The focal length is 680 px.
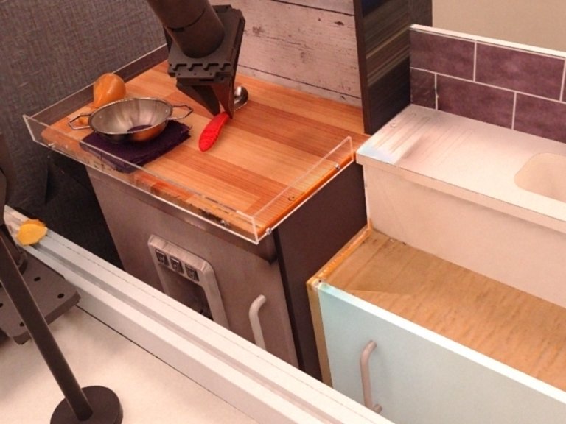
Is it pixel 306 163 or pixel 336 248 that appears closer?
pixel 306 163

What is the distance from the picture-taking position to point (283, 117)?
848 mm

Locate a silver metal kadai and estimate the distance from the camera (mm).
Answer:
(105, 122), 845 mm

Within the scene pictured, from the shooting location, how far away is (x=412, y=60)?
0.794m

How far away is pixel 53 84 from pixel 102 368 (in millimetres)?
507

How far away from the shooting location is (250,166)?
772 mm

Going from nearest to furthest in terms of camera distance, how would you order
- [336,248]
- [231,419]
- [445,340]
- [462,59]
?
[231,419] < [445,340] < [462,59] < [336,248]

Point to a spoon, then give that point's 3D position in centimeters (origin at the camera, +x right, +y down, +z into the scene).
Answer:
(213, 130), at (-8.4, -9.8, 81.8)

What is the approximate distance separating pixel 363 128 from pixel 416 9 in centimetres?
97.1

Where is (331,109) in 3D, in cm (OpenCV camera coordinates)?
(6.0, -12.9, 84.7)

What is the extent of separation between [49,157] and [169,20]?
15.33 inches

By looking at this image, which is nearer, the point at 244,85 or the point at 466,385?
the point at 466,385

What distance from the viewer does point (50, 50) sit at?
95.4 centimetres

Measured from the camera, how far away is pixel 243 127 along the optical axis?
0.842m

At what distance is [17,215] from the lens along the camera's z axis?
0.770 metres

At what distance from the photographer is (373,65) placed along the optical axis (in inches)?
29.19

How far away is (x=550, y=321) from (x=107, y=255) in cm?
74.0

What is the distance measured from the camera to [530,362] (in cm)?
65.5

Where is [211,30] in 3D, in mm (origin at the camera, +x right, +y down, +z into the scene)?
(-79, -202, 752)
